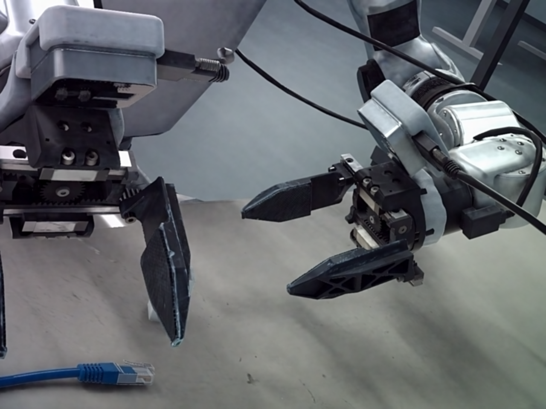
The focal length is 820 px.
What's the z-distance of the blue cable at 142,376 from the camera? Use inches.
17.7 inches.
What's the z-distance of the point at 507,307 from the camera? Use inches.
27.7 inches.
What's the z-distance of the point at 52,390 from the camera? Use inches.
16.9 inches.
